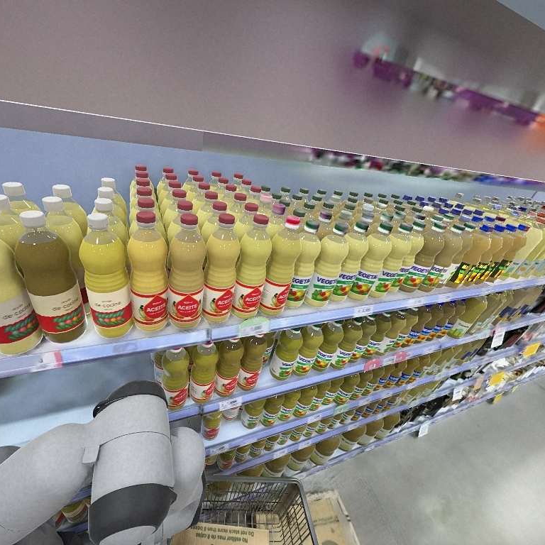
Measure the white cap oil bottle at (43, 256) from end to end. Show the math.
Physical span ~ 26.3 cm
Endpoints: (27, 210), (73, 340)
Span in the image = sqrt((73 - 27)**2 + (340 - 210)**2) = 138 px
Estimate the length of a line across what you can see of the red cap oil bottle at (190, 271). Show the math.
Physical span ~ 6.8 cm
Endpoints: (170, 271), (202, 271)
Span in the image = 202 - 170 = 32 px
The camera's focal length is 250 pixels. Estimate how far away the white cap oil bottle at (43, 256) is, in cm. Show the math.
Distance = focal length * physical span / span in the image = 250 * 26.3 / 138 = 47.6 cm
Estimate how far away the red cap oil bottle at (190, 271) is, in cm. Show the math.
Distance = focal length * physical span / span in the image = 250 * 6.8 / 32 = 53.1 cm
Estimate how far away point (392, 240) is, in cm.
74.8
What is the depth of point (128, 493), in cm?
32.2
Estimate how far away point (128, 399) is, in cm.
42.1
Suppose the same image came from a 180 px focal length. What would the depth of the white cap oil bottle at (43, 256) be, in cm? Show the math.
Distance = focal length * physical span / span in the image = 180 * 26.3 / 138 = 34.3 cm
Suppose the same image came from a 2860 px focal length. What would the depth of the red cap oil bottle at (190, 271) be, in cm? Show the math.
Distance = focal length * physical span / span in the image = 2860 * 6.8 / 32 = 607.8 cm
